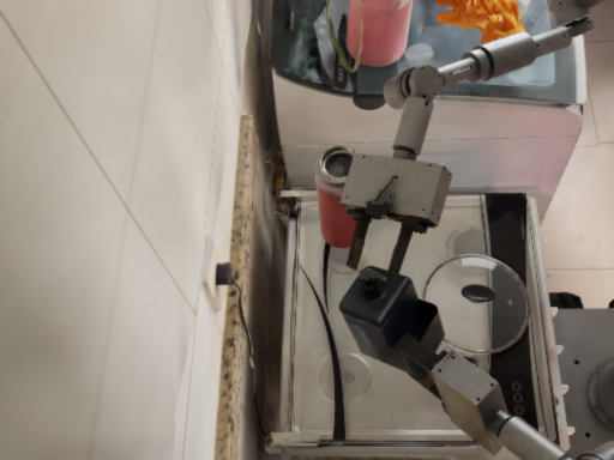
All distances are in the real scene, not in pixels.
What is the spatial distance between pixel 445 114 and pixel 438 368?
2.208 ft

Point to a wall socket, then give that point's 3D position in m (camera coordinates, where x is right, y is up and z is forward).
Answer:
[210,284], at (-0.146, -0.083, 1.097)

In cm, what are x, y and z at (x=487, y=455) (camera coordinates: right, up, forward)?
(34.2, -42.8, 137.0)

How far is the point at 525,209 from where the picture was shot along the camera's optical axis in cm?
146.9

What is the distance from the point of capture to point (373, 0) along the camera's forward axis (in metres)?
1.31

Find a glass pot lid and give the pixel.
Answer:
(479,300)

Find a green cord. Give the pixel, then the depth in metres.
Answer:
[342,56], 1.438 metres

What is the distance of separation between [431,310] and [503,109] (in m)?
0.55

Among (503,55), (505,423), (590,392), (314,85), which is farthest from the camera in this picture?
(590,392)

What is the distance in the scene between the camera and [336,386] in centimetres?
132.6

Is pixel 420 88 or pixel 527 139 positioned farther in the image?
pixel 527 139

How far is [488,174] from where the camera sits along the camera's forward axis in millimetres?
1701

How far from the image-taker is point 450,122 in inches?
59.67

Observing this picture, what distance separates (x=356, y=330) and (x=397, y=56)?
2.064 feet

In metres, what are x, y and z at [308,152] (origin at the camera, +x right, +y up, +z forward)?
(0.004, 0.174, 1.630)

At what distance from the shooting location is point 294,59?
1.46 m

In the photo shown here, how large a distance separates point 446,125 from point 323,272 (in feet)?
1.35

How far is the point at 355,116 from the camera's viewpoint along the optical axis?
4.945 feet

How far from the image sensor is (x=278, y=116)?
151.9 centimetres

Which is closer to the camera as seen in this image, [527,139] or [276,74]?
[276,74]
